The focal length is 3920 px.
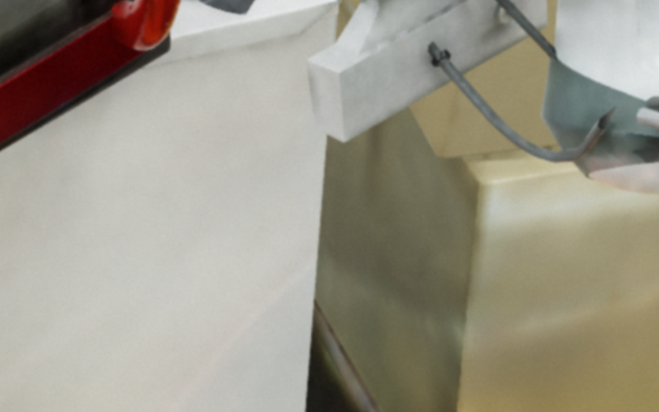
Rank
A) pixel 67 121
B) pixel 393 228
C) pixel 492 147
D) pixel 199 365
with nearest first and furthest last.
pixel 67 121 < pixel 199 365 < pixel 492 147 < pixel 393 228

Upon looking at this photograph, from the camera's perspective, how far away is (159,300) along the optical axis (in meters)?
2.18

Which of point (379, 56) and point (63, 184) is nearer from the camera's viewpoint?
point (379, 56)

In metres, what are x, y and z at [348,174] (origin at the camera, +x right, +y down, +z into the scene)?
(0.015, -0.026, 3.141)

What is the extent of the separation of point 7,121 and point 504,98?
958mm

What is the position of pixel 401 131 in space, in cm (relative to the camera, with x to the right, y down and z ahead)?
(5.5, -5.7, 299.8)

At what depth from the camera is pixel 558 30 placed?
172.4 cm

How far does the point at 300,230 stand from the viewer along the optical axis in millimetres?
2185

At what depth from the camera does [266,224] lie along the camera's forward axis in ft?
7.12

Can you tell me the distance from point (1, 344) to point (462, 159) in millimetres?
807

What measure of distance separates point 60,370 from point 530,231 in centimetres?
81.3

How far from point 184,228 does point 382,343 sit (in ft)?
3.39

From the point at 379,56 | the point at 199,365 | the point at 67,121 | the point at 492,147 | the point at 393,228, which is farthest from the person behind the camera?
the point at 393,228

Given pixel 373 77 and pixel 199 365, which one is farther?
pixel 199 365

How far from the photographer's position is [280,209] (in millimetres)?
2168

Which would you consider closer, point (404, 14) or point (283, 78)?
point (404, 14)

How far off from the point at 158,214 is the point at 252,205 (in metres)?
0.06

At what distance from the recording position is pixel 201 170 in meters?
2.12

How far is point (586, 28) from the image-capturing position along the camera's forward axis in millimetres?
1700

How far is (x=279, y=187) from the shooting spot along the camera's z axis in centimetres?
215.6

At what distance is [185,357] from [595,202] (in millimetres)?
779

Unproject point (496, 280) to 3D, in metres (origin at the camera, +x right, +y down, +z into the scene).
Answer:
(0.126, 0.056, 2.957)

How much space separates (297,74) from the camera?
2.11 meters
